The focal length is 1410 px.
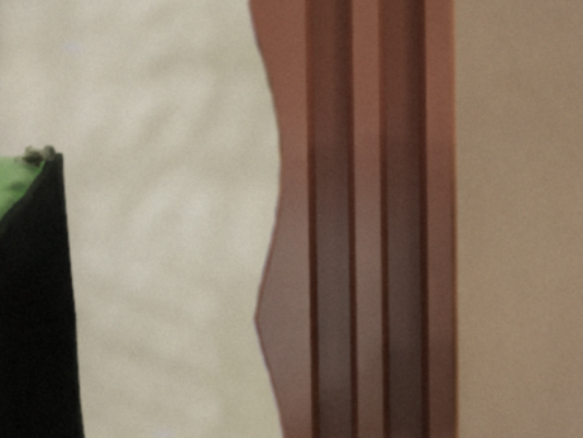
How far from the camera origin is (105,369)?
0.324 meters

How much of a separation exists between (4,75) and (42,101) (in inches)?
0.41

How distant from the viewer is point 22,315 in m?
0.089

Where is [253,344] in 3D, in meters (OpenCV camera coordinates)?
(-0.009, 0.029, 0.322)

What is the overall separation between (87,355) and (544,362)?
0.105 metres

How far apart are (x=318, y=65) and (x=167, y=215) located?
0.682 feet

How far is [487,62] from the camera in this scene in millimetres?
322

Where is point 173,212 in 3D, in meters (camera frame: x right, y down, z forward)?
(-0.026, -0.002, 0.321)

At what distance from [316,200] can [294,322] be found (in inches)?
0.40

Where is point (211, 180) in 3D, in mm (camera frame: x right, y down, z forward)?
(-18, -9, 320)

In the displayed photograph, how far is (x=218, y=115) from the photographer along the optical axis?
31.9 centimetres

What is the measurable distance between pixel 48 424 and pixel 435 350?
1.35 inches

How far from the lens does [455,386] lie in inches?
4.55

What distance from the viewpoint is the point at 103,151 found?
12.64 inches

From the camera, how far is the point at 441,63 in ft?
0.373

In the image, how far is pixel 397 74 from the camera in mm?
115

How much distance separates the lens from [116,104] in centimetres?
32.0
